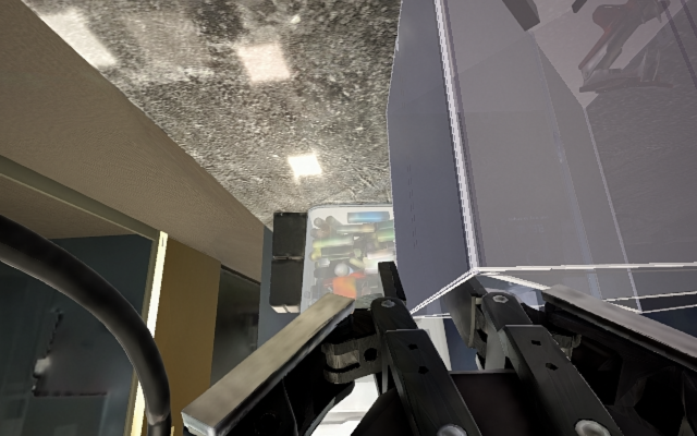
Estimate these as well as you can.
The spot at pixel (361, 85) vs. the spot at pixel (294, 249) — which is nearer the gripper?
Answer: The spot at pixel (361, 85).
What is the fingertip distance to the spot at pixel (367, 150)?
Answer: 191 mm.
